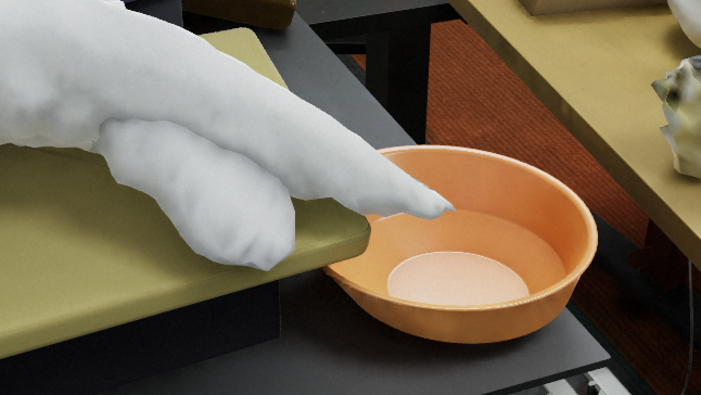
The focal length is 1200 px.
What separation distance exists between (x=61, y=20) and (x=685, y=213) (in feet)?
1.72

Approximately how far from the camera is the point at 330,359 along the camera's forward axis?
0.69 metres

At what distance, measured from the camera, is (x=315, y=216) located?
66.5 centimetres

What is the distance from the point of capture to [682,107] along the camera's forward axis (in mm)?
922

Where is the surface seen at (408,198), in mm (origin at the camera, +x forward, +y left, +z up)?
(627, -30, 0)

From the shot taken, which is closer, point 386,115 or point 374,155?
point 374,155

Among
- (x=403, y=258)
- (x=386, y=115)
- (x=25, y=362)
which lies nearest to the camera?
(x=25, y=362)

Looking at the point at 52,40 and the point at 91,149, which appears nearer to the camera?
the point at 52,40

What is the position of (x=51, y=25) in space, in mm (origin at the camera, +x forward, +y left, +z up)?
(596, 146, 84)

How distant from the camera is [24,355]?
633 millimetres

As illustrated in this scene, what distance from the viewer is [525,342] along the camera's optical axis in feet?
2.32

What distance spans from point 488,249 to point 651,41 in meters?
0.50

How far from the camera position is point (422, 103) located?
1641 mm

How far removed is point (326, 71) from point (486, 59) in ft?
6.20

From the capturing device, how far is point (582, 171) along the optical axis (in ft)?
7.94

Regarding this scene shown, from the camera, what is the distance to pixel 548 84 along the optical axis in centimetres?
110.4

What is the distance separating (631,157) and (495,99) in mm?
1701

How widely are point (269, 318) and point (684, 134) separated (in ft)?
1.32

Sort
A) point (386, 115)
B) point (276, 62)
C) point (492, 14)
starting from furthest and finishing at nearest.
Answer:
1. point (492, 14)
2. point (276, 62)
3. point (386, 115)

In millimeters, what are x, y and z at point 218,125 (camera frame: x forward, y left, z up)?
(618, 67, 37)

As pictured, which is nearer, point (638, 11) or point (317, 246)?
point (317, 246)

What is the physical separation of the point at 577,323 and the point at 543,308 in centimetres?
5.9

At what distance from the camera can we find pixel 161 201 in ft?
2.01
